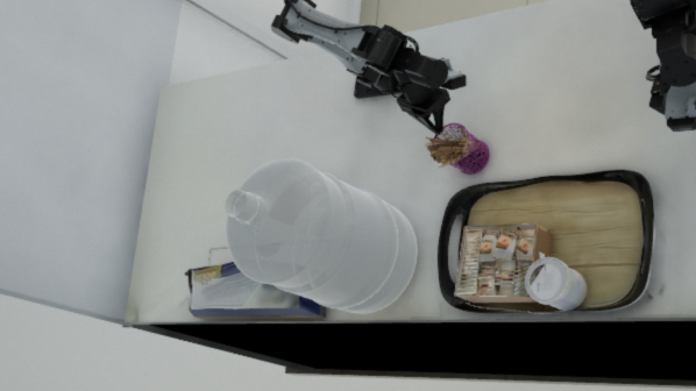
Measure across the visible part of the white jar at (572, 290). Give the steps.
Physical size ~ 7.8 cm
Edge pixels: (563, 310), (581, 274)
Size in the image = sqrt((581 - 563)**2 + (310 - 274)**2) = 40 px
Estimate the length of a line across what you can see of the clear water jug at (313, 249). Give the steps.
Physical size ~ 25.5 cm
Edge pixels: (293, 293), (345, 181)
Size in the image = sqrt((345 - 293)**2 + (293 - 181)**2) = 123 px
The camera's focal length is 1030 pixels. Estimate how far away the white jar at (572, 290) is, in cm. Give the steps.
Distance from the camera = focal length * physical size / size in the image = 1030 * 7.8 / 40 = 200.8 cm
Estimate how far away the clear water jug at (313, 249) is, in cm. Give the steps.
Distance from the camera = focal length * physical size / size in the image = 1030 * 25.5 / 123 = 213.5 cm
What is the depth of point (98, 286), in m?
2.799
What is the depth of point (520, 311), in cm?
206.4
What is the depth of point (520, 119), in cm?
220.7
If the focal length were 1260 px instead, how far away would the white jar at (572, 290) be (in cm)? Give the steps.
Distance from the camera = focal length * physical size / size in the image = 1260 * 7.8 / 40 = 245.7 cm
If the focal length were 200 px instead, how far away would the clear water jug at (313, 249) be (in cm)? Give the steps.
Distance from the camera = focal length * physical size / size in the image = 200 * 25.5 / 123 = 41.5 cm
